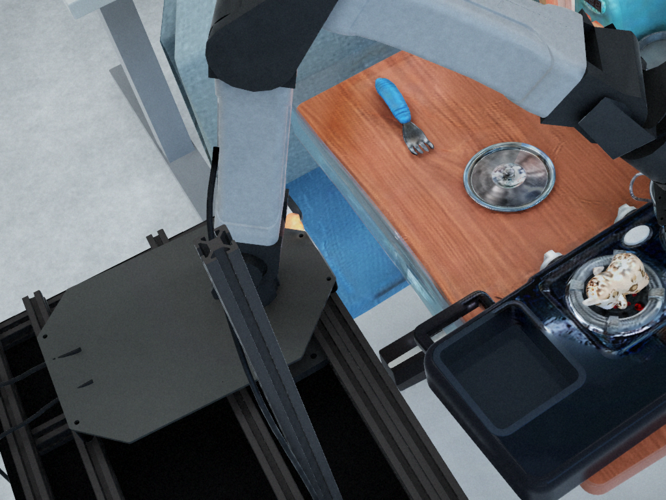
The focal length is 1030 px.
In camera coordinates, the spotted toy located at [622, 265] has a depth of 93.7cm.
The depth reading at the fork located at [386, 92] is 120.7cm.
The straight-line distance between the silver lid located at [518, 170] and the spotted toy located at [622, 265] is 21.8cm.
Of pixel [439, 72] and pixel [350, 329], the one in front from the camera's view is pixel [350, 329].
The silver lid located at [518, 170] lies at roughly 112.0cm from the camera.
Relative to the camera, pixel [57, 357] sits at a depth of 98.4cm.
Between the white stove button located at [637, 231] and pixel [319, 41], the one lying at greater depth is pixel [319, 41].
